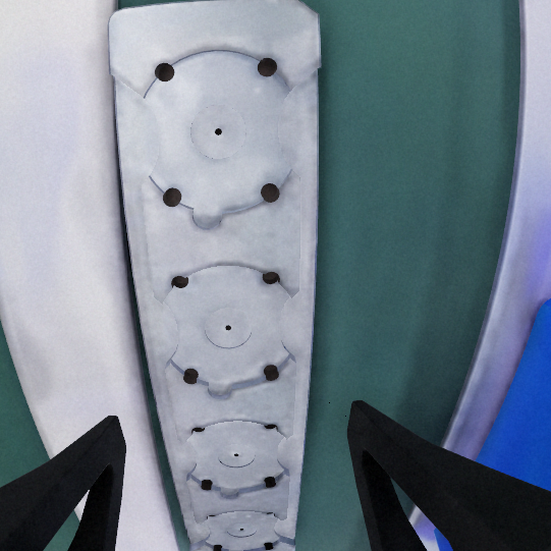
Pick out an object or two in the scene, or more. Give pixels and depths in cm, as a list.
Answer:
- light-grey tray [226, 179]: 8.8 cm

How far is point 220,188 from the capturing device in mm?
89

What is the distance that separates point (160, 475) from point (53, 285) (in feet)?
0.277

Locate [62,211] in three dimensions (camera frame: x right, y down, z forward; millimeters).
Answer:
(-56, -17, 93)

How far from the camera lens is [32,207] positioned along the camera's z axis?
3.61 inches

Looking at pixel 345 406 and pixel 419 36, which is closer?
pixel 419 36

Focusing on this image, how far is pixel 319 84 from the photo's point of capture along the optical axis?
0.092m

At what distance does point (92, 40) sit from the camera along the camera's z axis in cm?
7.8

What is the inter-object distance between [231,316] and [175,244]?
24 mm

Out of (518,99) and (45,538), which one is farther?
(518,99)

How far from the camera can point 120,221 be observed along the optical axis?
97 mm

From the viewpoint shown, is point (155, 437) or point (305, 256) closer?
point (305, 256)

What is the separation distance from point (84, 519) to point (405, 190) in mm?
126

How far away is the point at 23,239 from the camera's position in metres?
0.095

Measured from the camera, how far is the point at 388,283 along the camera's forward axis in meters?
0.116

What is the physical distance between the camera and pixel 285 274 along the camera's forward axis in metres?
0.096

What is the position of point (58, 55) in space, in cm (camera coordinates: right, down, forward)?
(-5.4, -5.6, 7.8)

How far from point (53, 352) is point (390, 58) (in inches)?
5.17
